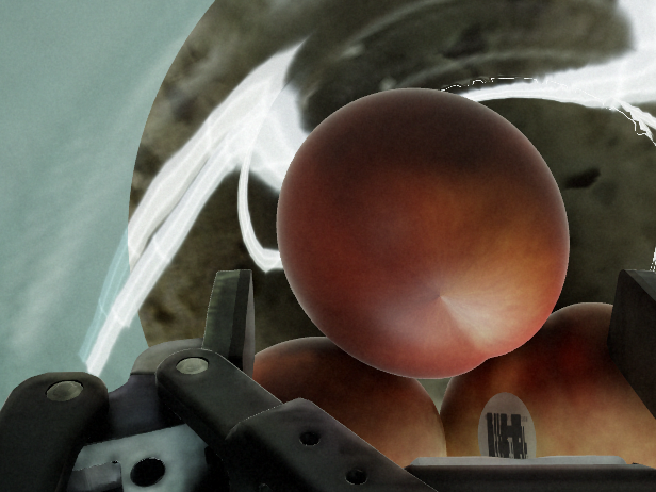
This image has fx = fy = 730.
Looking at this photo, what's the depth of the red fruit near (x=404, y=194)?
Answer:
Roughly 0.143 metres
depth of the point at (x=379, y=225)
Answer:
Roughly 0.144 metres
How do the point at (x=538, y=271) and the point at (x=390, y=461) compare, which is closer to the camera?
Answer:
The point at (x=390, y=461)
